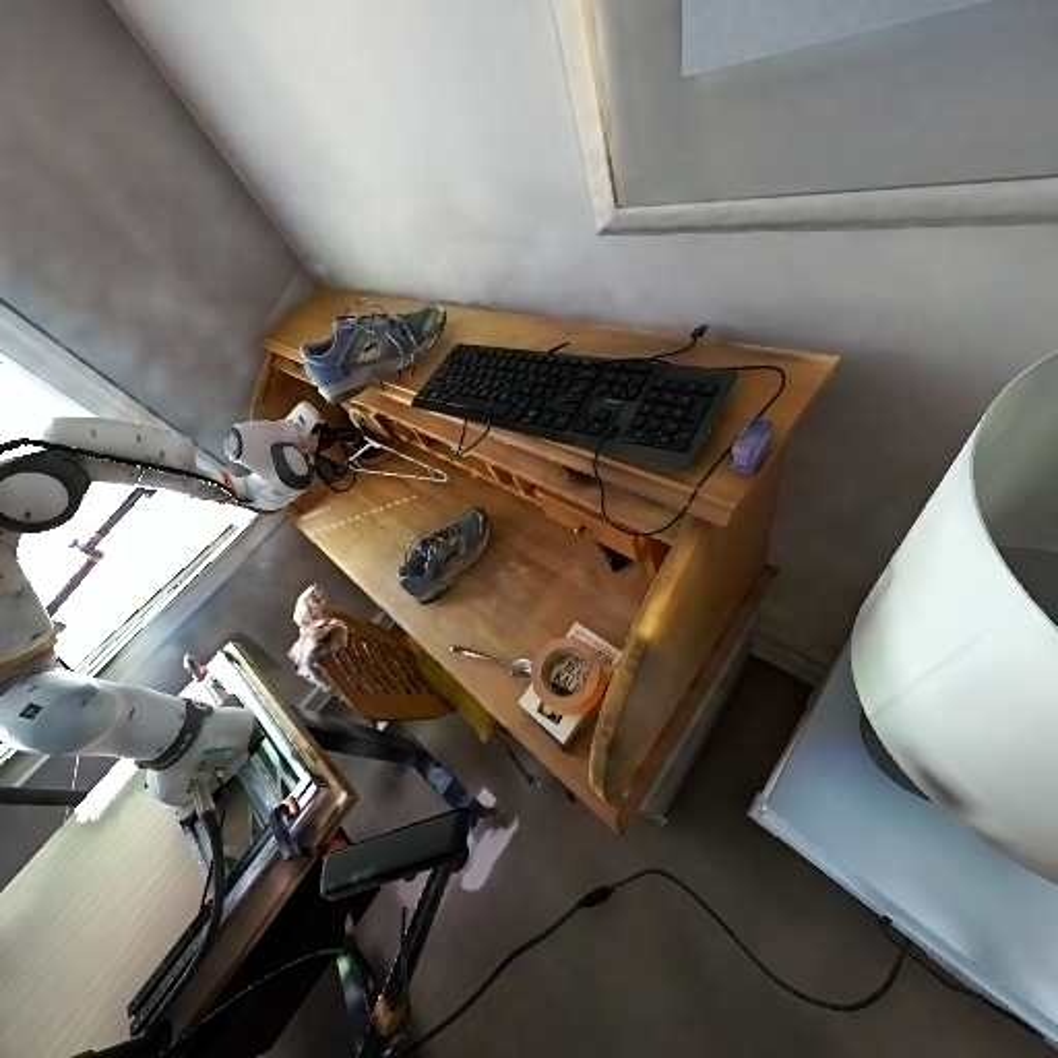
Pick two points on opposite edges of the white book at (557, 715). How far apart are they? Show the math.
Actual size: about 10.7 cm
Edge pixels: (525, 694), (577, 729)
Apparent size = sqrt((577 - 525)^2 + (729 - 694)^2) = 63 px
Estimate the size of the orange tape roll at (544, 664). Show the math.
Actual size: about 12.3 cm
Edge pixels: (568, 636), (568, 714)
Apparent size = 714 - 636 = 78 px
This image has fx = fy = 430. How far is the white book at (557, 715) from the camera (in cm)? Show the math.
Depth = focal length * actual size / apparent size = 430 * 10.7 / 63 = 73.0 cm
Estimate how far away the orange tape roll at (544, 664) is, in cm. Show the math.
Depth = focal length * actual size / apparent size = 430 * 12.3 / 78 = 67.8 cm
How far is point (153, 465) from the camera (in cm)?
71.3
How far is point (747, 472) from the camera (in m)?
0.416
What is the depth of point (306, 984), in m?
0.910
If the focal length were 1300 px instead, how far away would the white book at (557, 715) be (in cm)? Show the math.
Depth = focal length * actual size / apparent size = 1300 * 10.7 / 63 = 220.8 cm
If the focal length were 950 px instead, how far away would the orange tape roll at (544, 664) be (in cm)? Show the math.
Depth = focal length * actual size / apparent size = 950 * 12.3 / 78 = 149.8 cm
